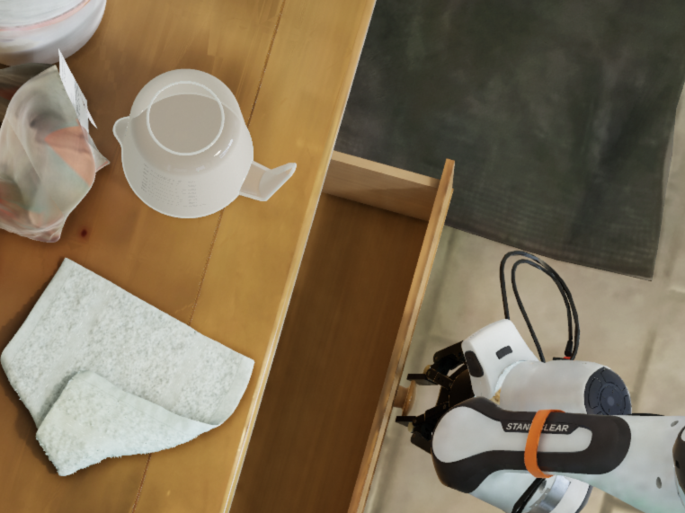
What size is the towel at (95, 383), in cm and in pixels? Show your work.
Real size ≈ 20.1 cm
Endpoints: (12, 338), (194, 438)
Apparent size = √((194 − 12)² + (438 − 338)²) = 208 px
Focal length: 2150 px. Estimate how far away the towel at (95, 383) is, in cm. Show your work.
Depth = focal length × real size / apparent size = 2150 × 20.1 / 208 = 207.8 cm
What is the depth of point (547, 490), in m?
2.220
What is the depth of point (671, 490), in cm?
203.1
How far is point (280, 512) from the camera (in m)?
2.553
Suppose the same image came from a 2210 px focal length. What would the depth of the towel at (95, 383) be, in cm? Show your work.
Depth = focal length × real size / apparent size = 2210 × 20.1 / 208 = 213.6 cm
